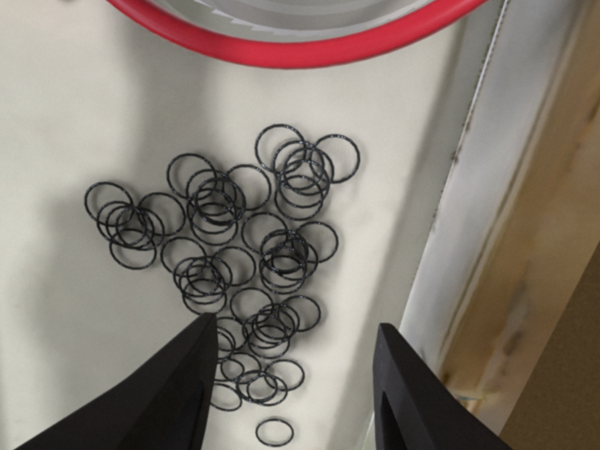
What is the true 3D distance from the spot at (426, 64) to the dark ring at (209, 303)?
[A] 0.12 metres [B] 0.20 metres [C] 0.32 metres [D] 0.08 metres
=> A
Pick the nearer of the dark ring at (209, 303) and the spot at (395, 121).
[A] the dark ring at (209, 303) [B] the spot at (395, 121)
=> B
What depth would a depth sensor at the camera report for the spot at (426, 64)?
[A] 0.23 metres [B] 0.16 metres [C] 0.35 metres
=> B
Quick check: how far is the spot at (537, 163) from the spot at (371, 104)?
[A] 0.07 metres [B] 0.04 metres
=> A
